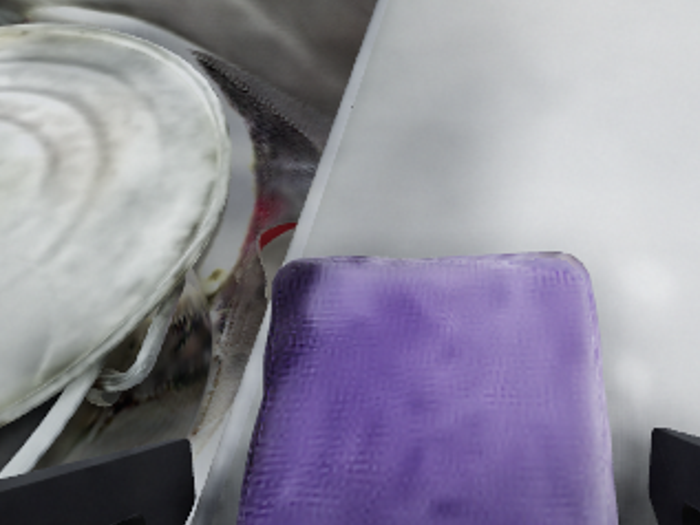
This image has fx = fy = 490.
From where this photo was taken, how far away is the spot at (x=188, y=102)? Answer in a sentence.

I'd say 0.417 m.

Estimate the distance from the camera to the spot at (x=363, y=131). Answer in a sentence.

It's about 0.151 m away.

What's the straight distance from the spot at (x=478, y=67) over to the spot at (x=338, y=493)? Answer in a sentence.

My estimate is 0.132 m.

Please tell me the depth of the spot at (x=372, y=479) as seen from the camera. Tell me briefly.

Around 0.082 m.

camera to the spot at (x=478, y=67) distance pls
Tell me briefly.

0.155 m or so.

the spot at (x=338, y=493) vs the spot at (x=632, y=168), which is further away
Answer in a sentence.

The spot at (x=632, y=168) is deeper.

